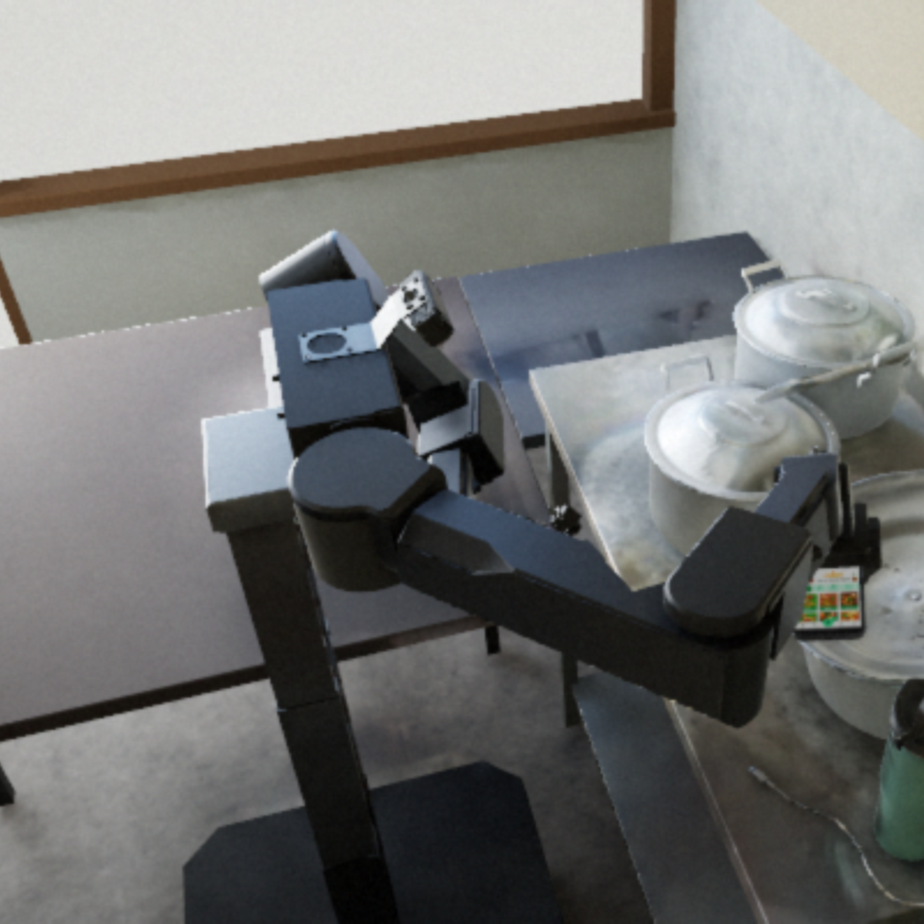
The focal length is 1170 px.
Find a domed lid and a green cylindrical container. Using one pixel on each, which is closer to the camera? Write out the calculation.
Domed lid: pixel (869, 322), depth ≈ 173.8 cm
Green cylindrical container: pixel (904, 772), depth ≈ 120.2 cm
Comparison: 120.2 < 173.8
Closer to the camera: green cylindrical container
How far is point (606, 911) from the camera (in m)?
2.237
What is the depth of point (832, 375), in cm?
164.9
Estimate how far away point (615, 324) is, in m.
2.451
